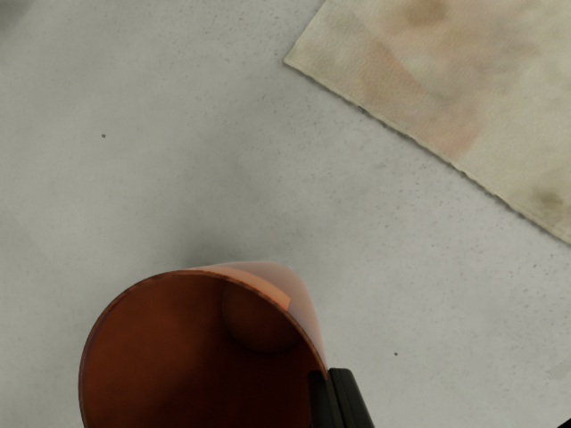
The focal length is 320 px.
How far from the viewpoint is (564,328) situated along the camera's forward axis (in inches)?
9.17

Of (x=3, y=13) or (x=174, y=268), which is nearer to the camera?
(x=174, y=268)

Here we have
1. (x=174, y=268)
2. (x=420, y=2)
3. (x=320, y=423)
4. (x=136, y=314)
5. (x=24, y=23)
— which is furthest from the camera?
(x=24, y=23)

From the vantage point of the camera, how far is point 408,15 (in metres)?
0.24

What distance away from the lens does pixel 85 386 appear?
0.10 m

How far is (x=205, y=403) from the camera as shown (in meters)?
0.13

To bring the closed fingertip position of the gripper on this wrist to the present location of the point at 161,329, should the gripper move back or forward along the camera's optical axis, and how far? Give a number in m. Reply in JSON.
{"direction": "forward", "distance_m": 0.039}

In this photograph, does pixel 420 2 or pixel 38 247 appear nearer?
pixel 420 2

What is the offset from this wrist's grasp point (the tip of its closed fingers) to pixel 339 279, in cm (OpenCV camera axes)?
(3.3, 0.0, 17.2)

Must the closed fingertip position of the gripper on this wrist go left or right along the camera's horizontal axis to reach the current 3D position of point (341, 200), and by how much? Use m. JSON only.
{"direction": "right", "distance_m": 0.034}

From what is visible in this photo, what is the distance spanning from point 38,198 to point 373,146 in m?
0.33

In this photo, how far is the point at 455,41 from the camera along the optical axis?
0.24 meters

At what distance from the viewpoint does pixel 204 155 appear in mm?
281

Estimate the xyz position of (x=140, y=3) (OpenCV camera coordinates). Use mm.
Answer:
(-133, -193, 289)

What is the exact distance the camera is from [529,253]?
0.24 metres

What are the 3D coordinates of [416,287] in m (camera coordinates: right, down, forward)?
(0.104, 0.059, 0.251)

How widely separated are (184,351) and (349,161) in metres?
0.18

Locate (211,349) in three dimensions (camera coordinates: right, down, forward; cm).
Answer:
(-3.7, 6.7, 15.7)

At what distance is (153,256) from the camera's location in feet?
0.96

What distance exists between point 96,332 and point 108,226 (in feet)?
0.77

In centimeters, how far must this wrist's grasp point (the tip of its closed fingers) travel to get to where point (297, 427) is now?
3.2

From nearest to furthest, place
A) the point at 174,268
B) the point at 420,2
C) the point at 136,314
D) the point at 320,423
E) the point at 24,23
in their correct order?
the point at 320,423 → the point at 136,314 → the point at 420,2 → the point at 174,268 → the point at 24,23

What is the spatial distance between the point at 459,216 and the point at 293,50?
7.39 inches

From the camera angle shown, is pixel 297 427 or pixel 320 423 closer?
pixel 320 423

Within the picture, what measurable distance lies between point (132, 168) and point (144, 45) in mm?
113

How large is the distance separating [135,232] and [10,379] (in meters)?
0.21

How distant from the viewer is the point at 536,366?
0.778 feet
